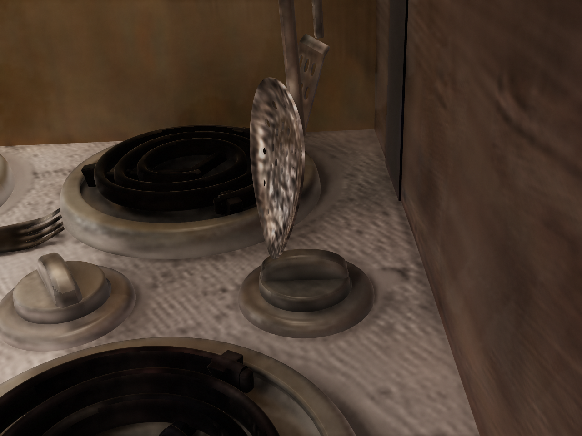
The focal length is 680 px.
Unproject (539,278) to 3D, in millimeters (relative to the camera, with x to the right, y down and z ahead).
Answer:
(55, 13, 150)

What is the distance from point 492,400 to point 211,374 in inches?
3.33

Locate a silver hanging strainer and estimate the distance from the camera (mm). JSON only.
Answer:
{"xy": [286, 200], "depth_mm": 175}

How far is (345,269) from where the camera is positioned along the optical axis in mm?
263

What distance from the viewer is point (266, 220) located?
19.3cm

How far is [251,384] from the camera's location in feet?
0.690

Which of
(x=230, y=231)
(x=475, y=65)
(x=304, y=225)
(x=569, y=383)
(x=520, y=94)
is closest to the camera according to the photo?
(x=569, y=383)

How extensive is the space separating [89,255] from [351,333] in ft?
0.424

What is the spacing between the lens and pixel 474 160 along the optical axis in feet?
0.654

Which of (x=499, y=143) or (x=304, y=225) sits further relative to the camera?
(x=304, y=225)

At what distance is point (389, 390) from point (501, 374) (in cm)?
5.2

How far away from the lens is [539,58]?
0.145m

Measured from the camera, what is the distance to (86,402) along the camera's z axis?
206mm

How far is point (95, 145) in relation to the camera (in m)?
0.426

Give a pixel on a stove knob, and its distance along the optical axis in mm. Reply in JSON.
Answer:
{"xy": [42, 300], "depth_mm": 258}

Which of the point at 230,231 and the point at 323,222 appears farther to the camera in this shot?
the point at 323,222

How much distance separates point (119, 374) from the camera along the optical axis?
0.209 meters

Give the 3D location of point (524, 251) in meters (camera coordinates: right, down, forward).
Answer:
(0.055, 0.008, 0.160)

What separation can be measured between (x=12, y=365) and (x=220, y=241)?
100mm
